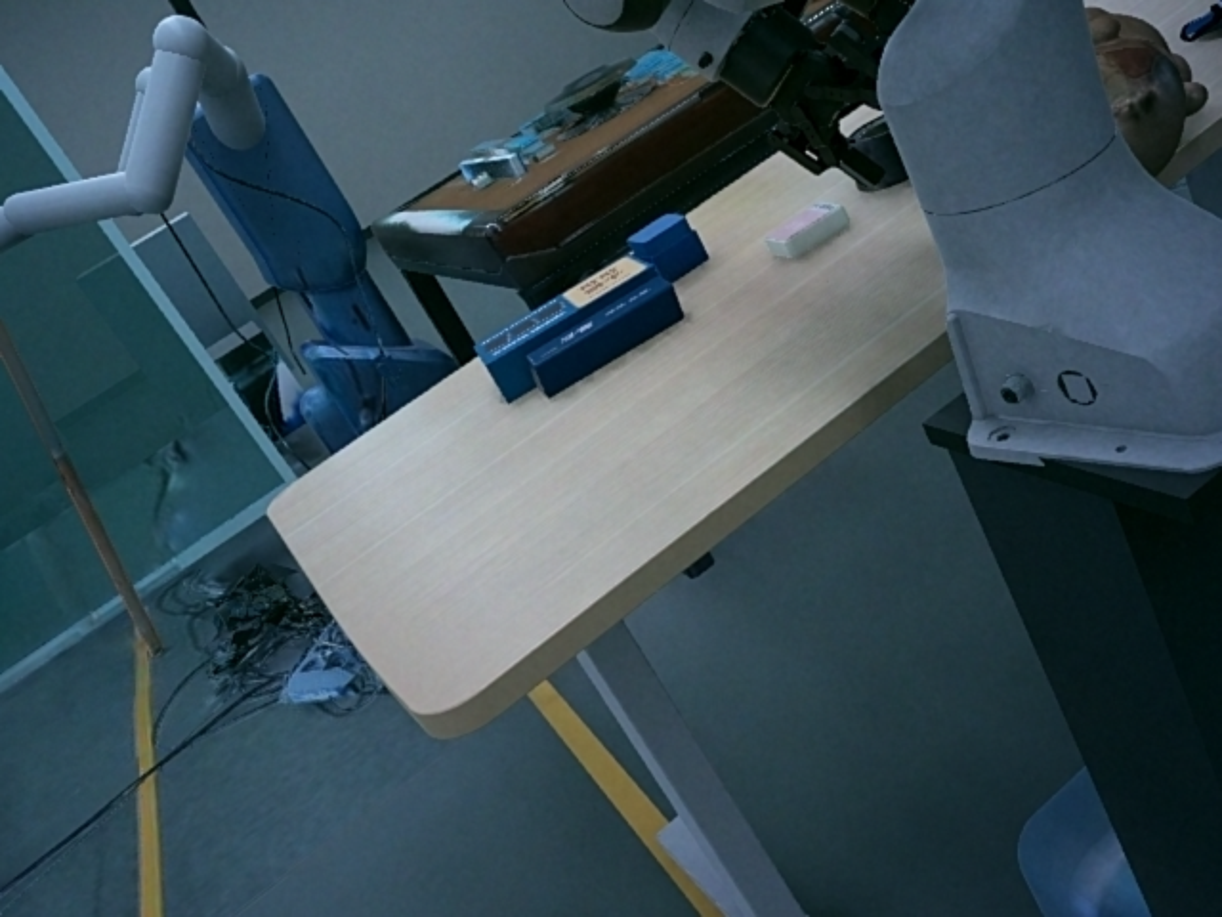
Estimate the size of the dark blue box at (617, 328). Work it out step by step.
True size ≈ 16.7 cm
Opposite edges: (534, 378), (675, 294)
Apparent size = √((675 - 534)² + (378 - 294)²) = 164 px
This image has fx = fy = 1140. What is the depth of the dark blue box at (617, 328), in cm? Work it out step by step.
Distance from the camera = focal length · true size / apparent size = 1140 · 16.7 / 164 = 116.1 cm
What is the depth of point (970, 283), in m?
0.642
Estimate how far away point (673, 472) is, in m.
0.881
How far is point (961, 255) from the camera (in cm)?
63.8
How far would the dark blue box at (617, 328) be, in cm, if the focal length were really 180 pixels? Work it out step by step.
Distance from the camera = focal length · true size / apparent size = 180 · 16.7 / 164 = 18.3 cm
